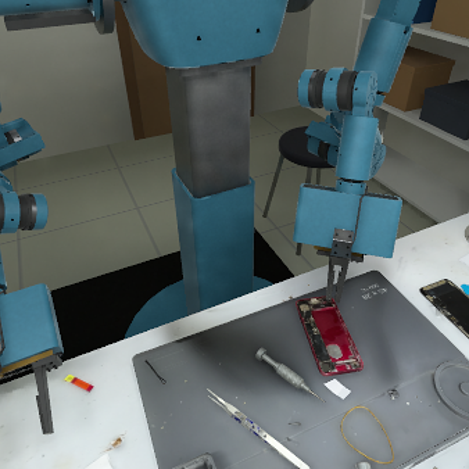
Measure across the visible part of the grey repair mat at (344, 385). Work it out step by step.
True size ≈ 45.2 cm
Edge pixels: (154, 453), (455, 346)
Apparent size = √((455 − 154)² + (453 − 346)²) = 319 px
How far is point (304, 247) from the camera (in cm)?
192.7
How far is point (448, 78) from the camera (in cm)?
205.6
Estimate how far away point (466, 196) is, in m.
2.131
